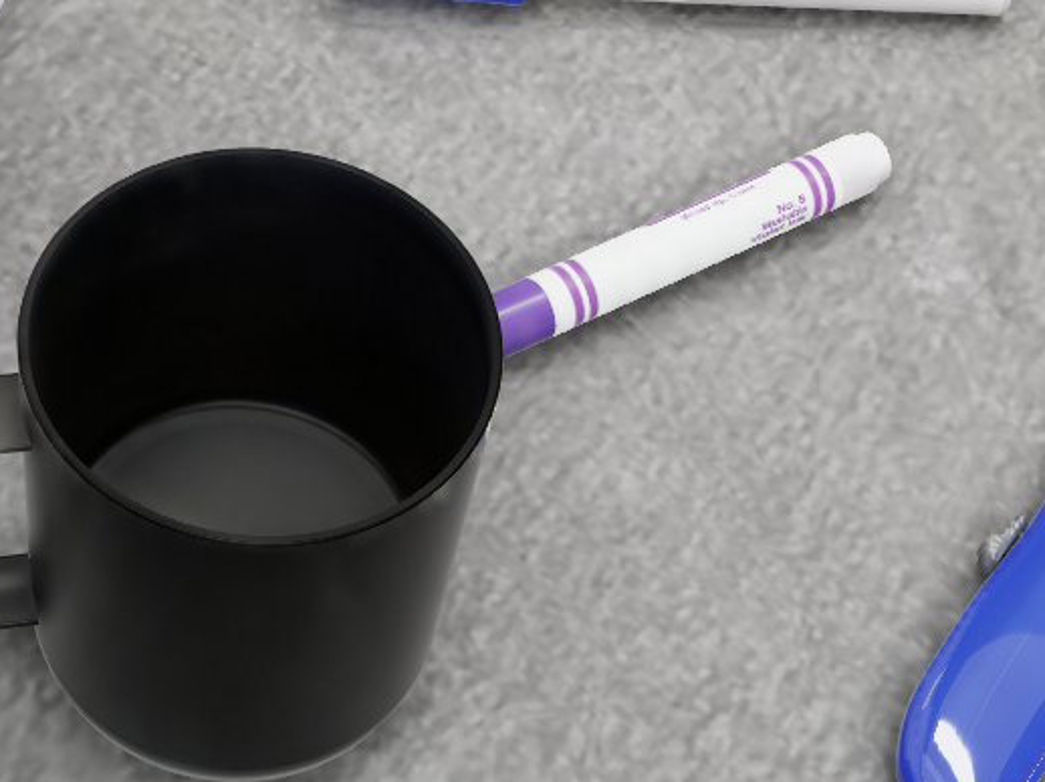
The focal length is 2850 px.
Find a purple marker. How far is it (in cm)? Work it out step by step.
Location: (636, 256)
Edges: (700, 199), (726, 257)
Size in pixels = sqrt((726 - 700)^2 + (257 - 199)^2) = 64 px
Real size ≈ 1.4 cm
Distance = focal length * real size / size in pixels = 2850 * 1.4 / 64 = 62.3 cm
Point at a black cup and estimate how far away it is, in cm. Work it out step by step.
Location: (176, 357)
Edges: (65, 693), (359, 169)
Size in pixels = sqrt((359 - 65)^2 + (693 - 169)^2) = 601 px
Real size ≈ 11.4 cm
Distance = focal length * real size / size in pixels = 2850 * 11.4 / 601 = 54.1 cm
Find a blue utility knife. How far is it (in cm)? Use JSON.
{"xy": [1001, 680], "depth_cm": 57.4}
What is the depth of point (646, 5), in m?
0.677
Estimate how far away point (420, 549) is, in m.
0.489
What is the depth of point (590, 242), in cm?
63.9
